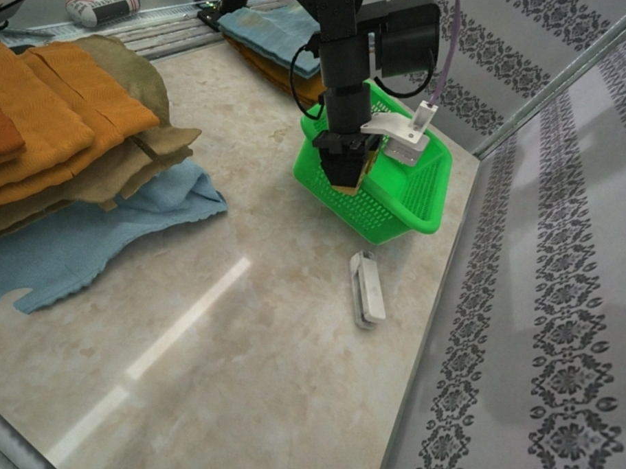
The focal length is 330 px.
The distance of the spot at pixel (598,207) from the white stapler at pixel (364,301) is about 33 centimeters.
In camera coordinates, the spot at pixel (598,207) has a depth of 49 centimeters.
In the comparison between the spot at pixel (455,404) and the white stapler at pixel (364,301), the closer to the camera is the spot at pixel (455,404).
